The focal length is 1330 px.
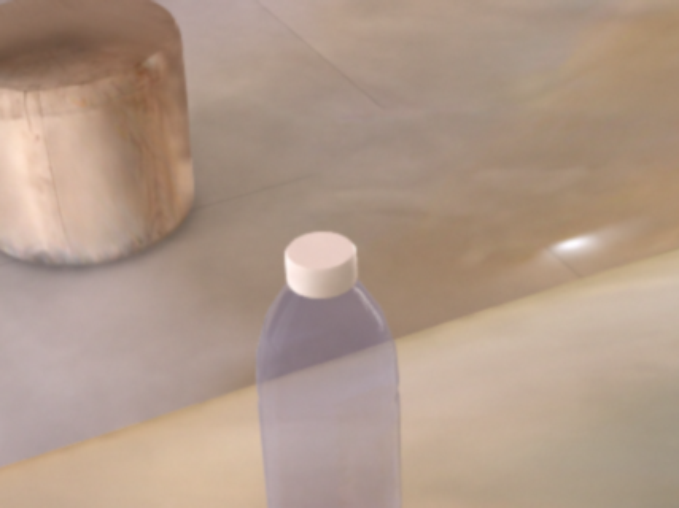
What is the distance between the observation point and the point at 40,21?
5.728 feet

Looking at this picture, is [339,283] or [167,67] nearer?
[339,283]

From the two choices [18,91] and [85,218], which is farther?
[85,218]

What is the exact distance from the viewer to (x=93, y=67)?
1.623 metres

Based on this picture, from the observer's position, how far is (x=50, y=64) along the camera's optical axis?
1635 mm

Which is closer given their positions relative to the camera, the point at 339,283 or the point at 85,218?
the point at 339,283

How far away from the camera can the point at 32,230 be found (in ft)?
5.629

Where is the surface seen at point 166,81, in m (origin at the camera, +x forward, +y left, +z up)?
(1.688, 0.221, 0.220)

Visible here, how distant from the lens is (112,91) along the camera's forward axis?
162.1 centimetres

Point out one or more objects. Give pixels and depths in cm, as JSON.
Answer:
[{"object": "translucent purple bottle", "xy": [307, 340], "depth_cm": 55.3}]

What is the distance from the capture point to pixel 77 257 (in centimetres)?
173.4

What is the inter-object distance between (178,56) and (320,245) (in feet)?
3.946

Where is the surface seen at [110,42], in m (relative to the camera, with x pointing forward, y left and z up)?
(1.681, 0.290, 0.269)

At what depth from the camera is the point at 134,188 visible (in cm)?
170.9

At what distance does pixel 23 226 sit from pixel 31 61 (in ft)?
0.712

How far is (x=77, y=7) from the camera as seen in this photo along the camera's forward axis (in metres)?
1.780

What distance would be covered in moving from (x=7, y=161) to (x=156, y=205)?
0.203 m

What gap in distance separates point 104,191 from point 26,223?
11.4 cm
